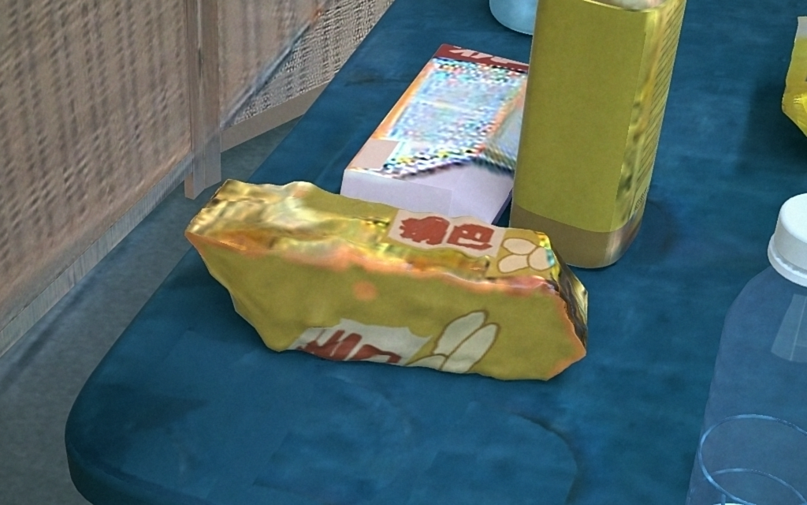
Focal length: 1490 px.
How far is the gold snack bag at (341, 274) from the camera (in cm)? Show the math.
True size ≈ 17.4 cm
Endpoints: (198, 252), (587, 313)
Apparent size = √((587 - 198)² + (313 - 252)²) = 394 px
Depth = focal length · true size / apparent size = 1490 · 17.4 / 394 = 65.8 cm
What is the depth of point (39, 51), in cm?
157.7
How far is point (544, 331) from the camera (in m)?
0.652
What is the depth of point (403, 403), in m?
0.658
